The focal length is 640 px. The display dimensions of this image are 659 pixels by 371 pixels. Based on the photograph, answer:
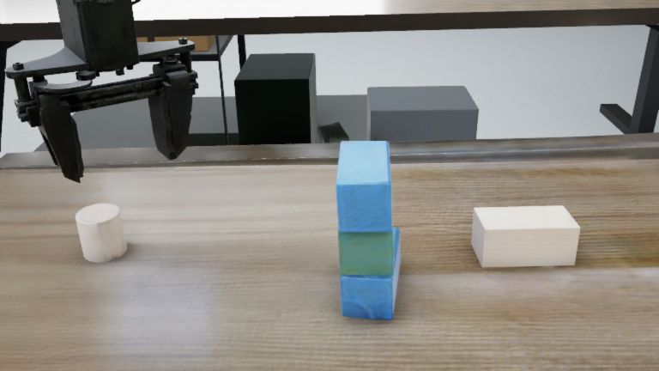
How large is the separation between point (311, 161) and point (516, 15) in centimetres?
21.0

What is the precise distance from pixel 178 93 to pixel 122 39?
0.044m

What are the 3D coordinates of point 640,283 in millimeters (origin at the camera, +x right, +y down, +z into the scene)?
(195, 61, 398)

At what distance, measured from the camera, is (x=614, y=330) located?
0.358m

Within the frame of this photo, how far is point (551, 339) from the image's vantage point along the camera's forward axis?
352mm

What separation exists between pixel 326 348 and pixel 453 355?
6.9cm

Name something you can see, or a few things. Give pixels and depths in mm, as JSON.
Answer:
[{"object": "natural wood rectangular block", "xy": [530, 238], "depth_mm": 407}, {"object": "natural wood cylinder", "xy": [97, 217], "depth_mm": 422}, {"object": "blue rectangular block", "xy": [371, 159], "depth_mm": 356}]

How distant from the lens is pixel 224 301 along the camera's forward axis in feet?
1.273

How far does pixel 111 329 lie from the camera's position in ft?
1.202

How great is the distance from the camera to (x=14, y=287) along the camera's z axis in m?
0.405

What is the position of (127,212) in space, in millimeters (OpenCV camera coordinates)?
(-157, 21, 493)

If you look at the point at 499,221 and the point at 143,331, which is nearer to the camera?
the point at 143,331

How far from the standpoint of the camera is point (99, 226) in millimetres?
417

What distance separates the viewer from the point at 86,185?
53.7 cm

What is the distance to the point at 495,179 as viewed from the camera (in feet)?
1.750

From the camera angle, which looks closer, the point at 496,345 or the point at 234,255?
the point at 496,345

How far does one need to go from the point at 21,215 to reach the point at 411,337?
32.0cm

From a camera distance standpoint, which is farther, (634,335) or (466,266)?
(466,266)
